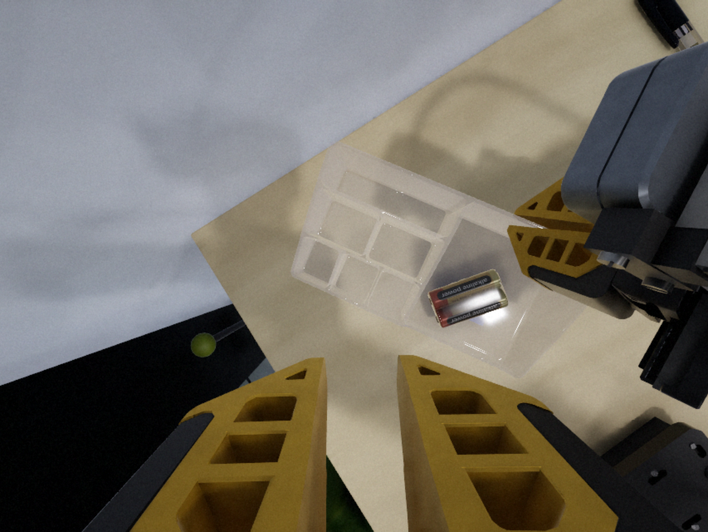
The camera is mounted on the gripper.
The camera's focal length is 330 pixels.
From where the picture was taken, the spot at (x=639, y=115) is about 82 millimetres away.
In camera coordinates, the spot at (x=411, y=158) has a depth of 262 millimetres.
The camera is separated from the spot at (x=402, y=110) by 261 millimetres.
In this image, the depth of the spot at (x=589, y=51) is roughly 260 millimetres.
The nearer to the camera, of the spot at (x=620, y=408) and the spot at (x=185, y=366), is the spot at (x=620, y=408).
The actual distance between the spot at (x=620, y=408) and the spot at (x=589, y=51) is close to 280 millimetres.
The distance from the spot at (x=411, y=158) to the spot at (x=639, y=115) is 188 millimetres.
